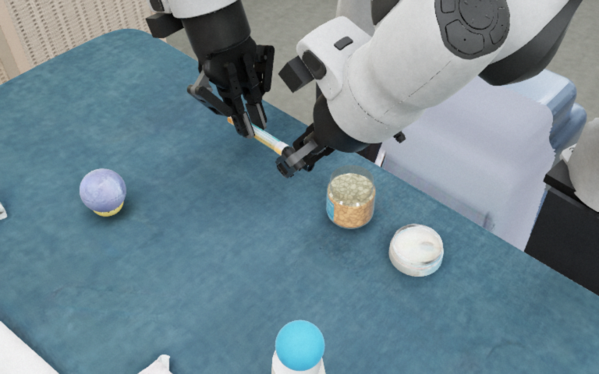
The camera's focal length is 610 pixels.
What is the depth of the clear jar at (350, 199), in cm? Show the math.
True size ≈ 8.9 cm
Endpoints: (349, 228), (352, 165)
Apparent size = sqrt((352 - 349)^2 + (228 - 165)^2) = 63 px
Depth = focal length * true size / apparent size = 610 * 8.9 / 63 = 86.2 cm
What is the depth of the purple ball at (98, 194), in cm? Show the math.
True size ≈ 6.2 cm
Endpoints: (87, 206), (118, 174)
Apparent size = sqrt((118 - 87)^2 + (206 - 174)^2) = 45 px
Depth = focal length * true size / apparent size = 610 * 6.2 / 45 = 84.0 cm
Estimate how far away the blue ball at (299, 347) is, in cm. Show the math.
True size ≈ 4.9 cm
Endpoints: (299, 320), (299, 370)
Apparent size = 370 - 320 = 50 px
Depth = focal length * true size / apparent size = 610 * 4.9 / 50 = 59.8 cm
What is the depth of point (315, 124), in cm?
64.0
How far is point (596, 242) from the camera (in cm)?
89.7
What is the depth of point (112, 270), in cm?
82.1
